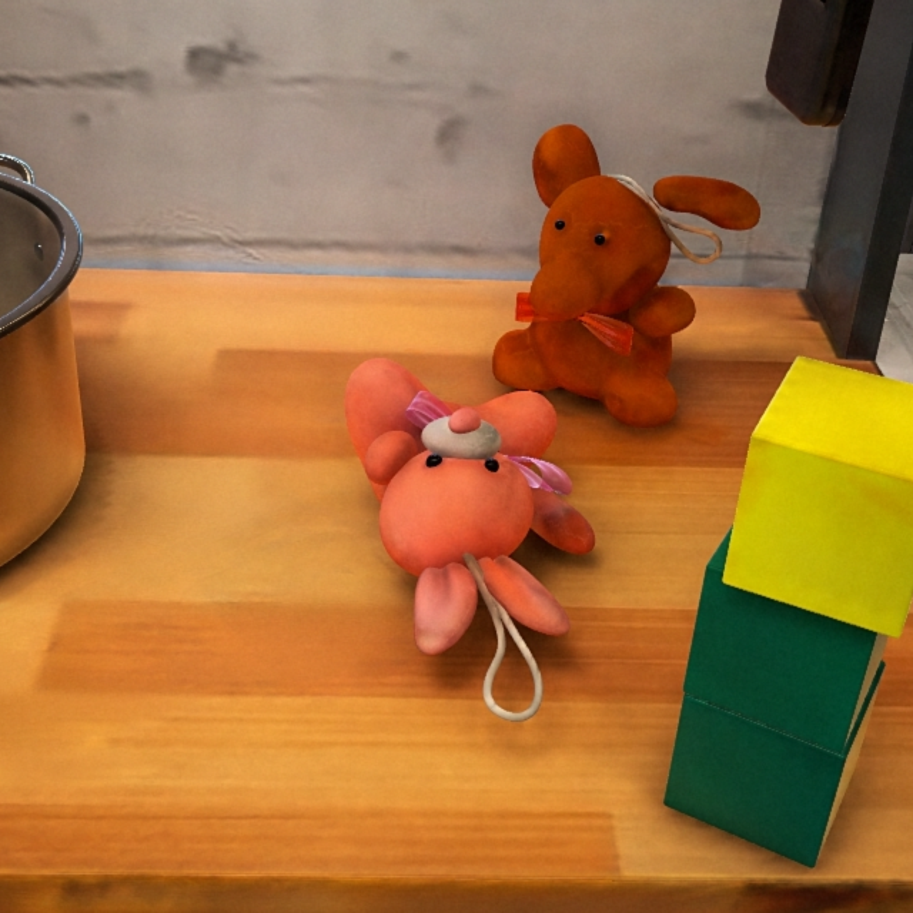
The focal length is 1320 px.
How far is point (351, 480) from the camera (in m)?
0.343
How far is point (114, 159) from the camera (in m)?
0.423
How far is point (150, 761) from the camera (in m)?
0.259
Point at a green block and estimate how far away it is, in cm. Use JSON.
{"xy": [743, 768], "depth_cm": 23.8}
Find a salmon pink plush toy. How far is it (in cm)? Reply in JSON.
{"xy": [462, 522], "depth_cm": 28.2}
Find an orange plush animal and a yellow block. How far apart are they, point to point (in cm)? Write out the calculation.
Orange plush animal: pixel (616, 274), depth ≈ 34.8 cm
Yellow block: pixel (852, 514), depth ≈ 19.9 cm
Gap across the image ≈ 5.9 cm
Depth gap = 34.8 - 19.9 = 14.9 cm
Straight-line distance = sqrt(gap across the image^2 + depth gap^2) = sqrt(5.9^2 + 14.9^2) = 16.0 cm
